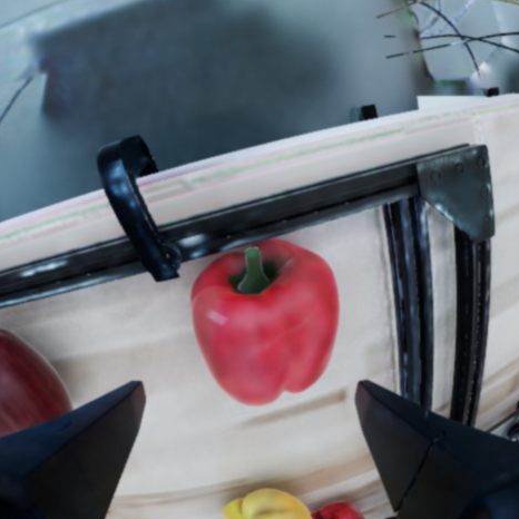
fingers -> the spot at 296,297: lateral, vertical, depth?
Right 0.019 meters, up 0.024 meters, forward 0.031 meters.
